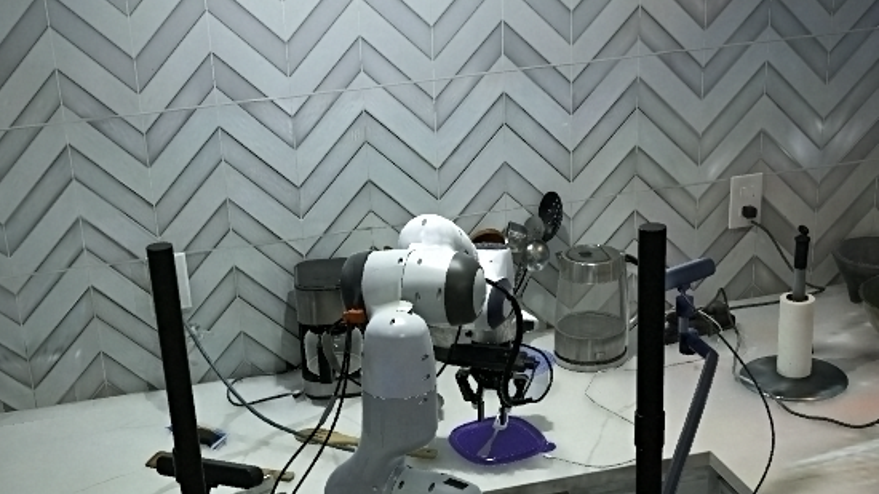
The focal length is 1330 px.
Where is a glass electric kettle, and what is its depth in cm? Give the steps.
Location: (588, 274)
Opposite edges: (596, 245), (596, 361)
Apparent size = 361 - 245 = 116 px
Real size ≈ 24.4 cm
Depth = focal length · real size / apparent size = 1330 · 24.4 / 116 = 279.8 cm
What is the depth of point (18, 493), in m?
2.46
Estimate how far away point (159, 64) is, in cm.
256.7
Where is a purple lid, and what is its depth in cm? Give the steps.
Location: (512, 450)
Opposite edges: (454, 449), (541, 431)
Apparent size = √((541 - 454)² + (449 - 431)²) = 89 px
Real size ≈ 17.5 cm
Depth = focal length · real size / apparent size = 1330 · 17.5 / 89 = 261.5 cm
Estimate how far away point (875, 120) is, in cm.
298.1
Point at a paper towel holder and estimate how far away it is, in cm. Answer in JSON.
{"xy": [812, 382], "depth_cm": 263.9}
